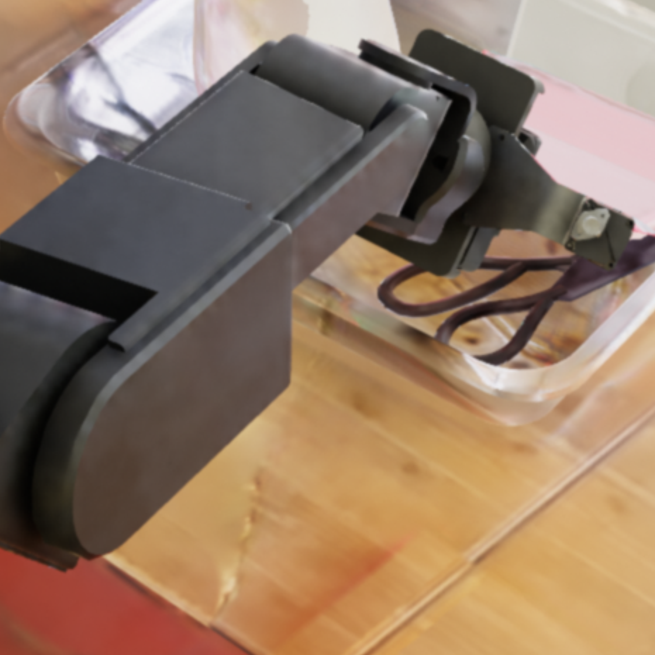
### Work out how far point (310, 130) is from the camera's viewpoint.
Looking through the camera, point (310, 130) is about 1.64 m away.

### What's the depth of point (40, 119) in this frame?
Judging by eye, point (40, 119) is 1.94 m from the camera.

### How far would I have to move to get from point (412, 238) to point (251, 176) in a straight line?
distance from point (412, 238) to point (251, 176) is roughly 0.19 m

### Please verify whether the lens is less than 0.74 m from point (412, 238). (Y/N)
N

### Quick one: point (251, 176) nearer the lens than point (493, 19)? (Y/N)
Y

